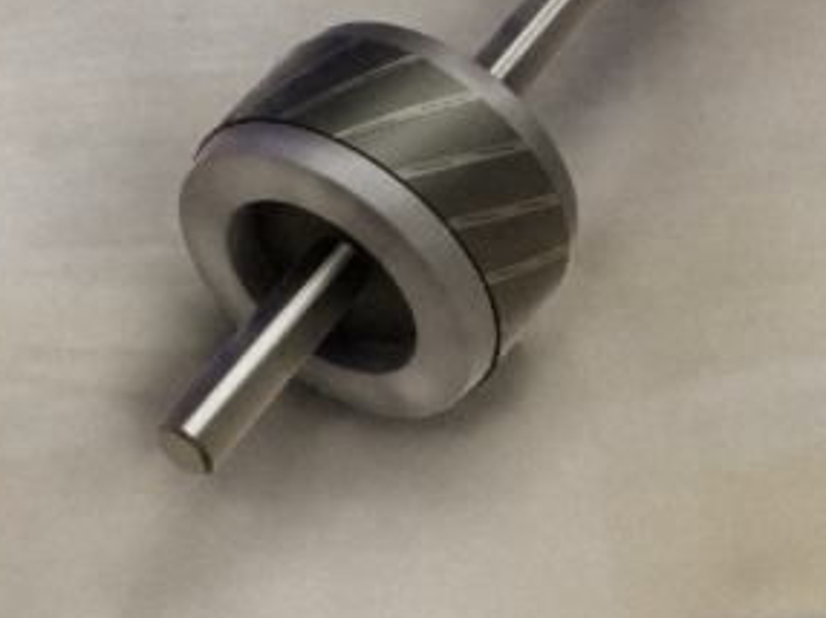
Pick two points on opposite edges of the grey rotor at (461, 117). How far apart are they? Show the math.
True size: about 3.7 cm
Edge pixels: (356, 20), (577, 225)
Size in pixels = sqrt((577 - 356)^2 + (225 - 20)^2) = 301 px
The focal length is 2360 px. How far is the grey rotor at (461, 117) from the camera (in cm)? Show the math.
Depth = focal length * true size / size in pixels = 2360 * 3.7 / 301 = 29.0 cm
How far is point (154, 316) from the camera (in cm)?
31.2
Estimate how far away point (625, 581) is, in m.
0.281
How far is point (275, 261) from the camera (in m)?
0.296
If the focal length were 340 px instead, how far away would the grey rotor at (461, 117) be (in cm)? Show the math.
Depth = focal length * true size / size in pixels = 340 * 3.7 / 301 = 4.2 cm
